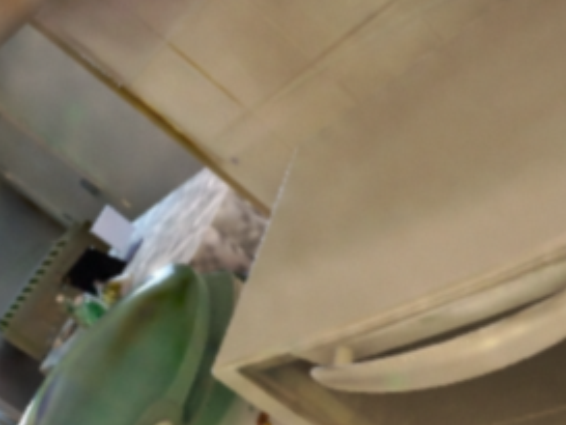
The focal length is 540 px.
1. From the camera's point of view, is point <206, 156> or point <164, 417> farther away? Answer in a sentence.
That's point <206, 156>.
2. Measure how far point <436, 301> and point <531, 274> are from each other. Report lengths in centimeters. A rough figure will do. Tell me briefly.
~4 cm
3. How far is point <94, 328> from me, looking through this camera? Report lengths in centimeters. A rough figure will do. Answer in a sentence.
That's 46 cm.
4. What's the camera's distance to point <129, 421>? Report lengths in centimeters. A rough figure will do. Answer in a sentence.
I'd say 34 cm.
5. Point <206, 156> and point <156, 79>: distance? Report lengths in centimeters. A rough figure will do. Tell me briefly.
Estimated: 12 cm.
6. Under 10 cm from the camera, point <436, 301>?
no
7. What depth would a depth sensor at the camera report for point <531, 274>? Report lengths in centimeters. A rough figure will do. Tell me briefly.
Around 18 cm.
8. Check whether the distance from the camera to point <156, 79> exceeds 100 cm.
no
